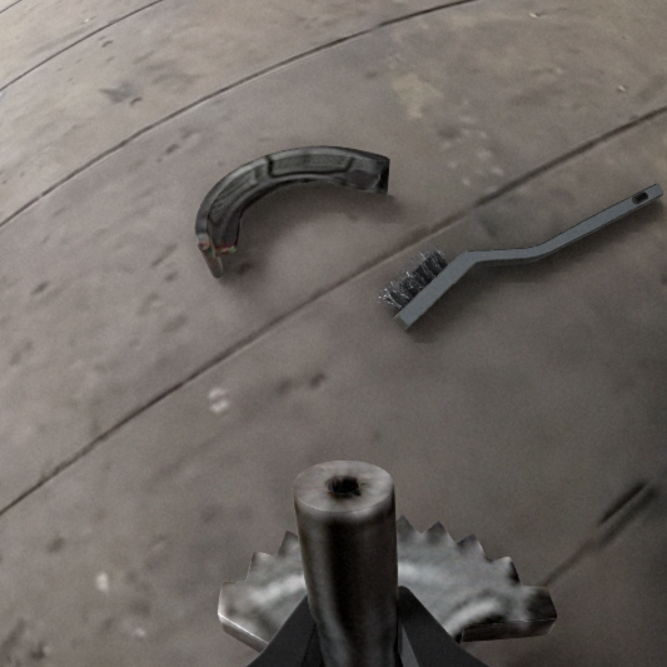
Question: Checking: how far is the curved metal shoe at (293, 163) from my camera right now?
A. 115 mm
B. 180 mm
C. 283 mm
D. 73 mm
Answer: C

Question: Checking: how far is the grey wire brush at (434, 268) from my camera right now?
A. 263 mm
B. 131 mm
Answer: A

Question: Checking: how far is the point at (307, 616) from my camera right now?
A. 167 mm
B. 119 mm
C. 85 mm
Answer: C

Question: Checking: how far is the point at (434, 578) from my camera right now?
A. 240 mm
B. 132 mm
Answer: B

Question: Checking: how far is the point at (240, 620) from my camera right now?
A. 121 mm
B. 231 mm
Answer: A

Question: Checking: how far is the point at (368, 616) from my camera right now?
A. 78 mm
B. 163 mm
Answer: A

